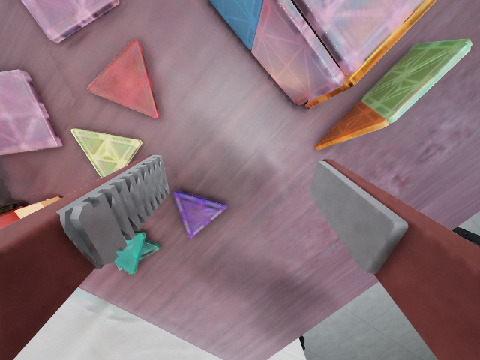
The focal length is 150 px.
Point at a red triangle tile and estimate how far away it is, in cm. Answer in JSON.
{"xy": [116, 78], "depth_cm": 15.5}
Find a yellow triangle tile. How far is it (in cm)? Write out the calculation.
Position in the image: (124, 149)
Edges: (99, 175), (107, 134)
Size in the image = √((107 − 99)² + (175 − 134)²) = 42 px
Actual size ≈ 5.0 cm
Depth = focal length × actual size / size in the image = 150 × 5.0 / 42 = 17.9 cm
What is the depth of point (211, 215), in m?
0.205
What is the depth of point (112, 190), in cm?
4.3
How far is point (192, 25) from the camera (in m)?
0.152
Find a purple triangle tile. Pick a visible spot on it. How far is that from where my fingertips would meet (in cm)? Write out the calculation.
Where the fingertips would meet: pixel (239, 176), depth ≈ 7.4 cm
Purple triangle tile: pixel (189, 206), depth ≈ 20.0 cm
Forward = object depth − fingertip depth = 20.0 − 7.4 = 12.6 cm
Right of the fingertips ≈ -6.6 cm
Down from the fingertips ≈ 3.6 cm
Distance = √(forward² + right² + down²) = √(12.6² + (-6.6)² + 3.6²) = 14.7 cm
